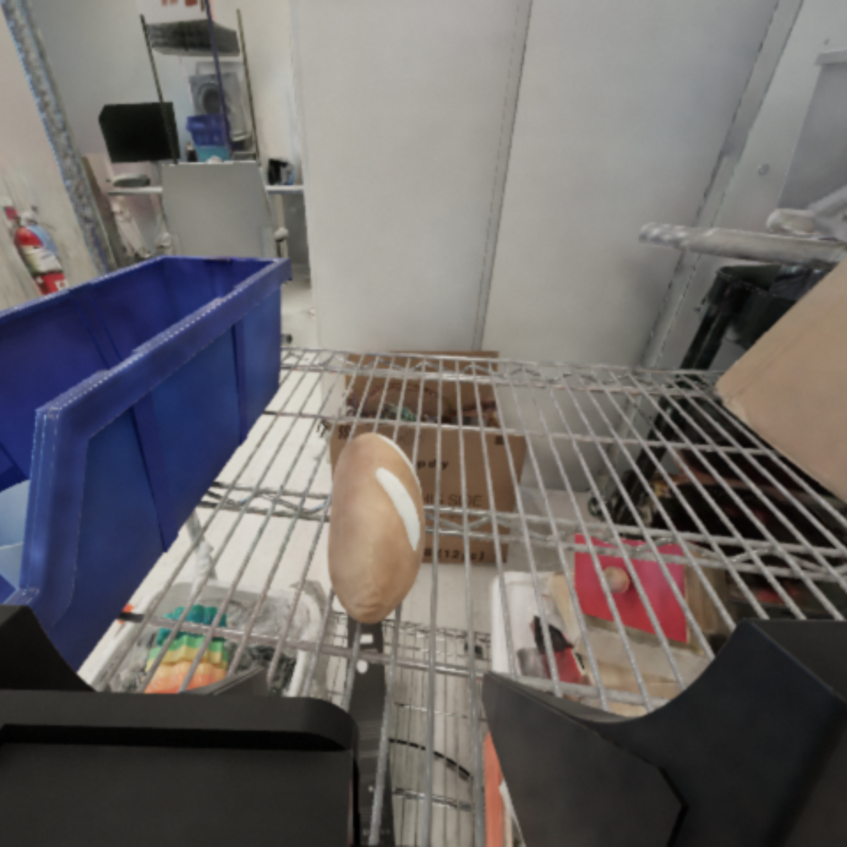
Is 100 mm more than the distance from the fingertips to the spot at pixel (57, 406)? (yes/no) No
How far should I advance the hand so its fingertips are level with the spot at pixel (671, 620)? Use a full sentence. Counting only the direction the gripper points, the spot at pixel (671, 620) is ahead of the jaw tips by 227 mm.
The spot at pixel (671, 620) is on the left or the right of the end effector? Use a full sentence. To bring the tool in line with the spot at pixel (671, 620), nudge it right.
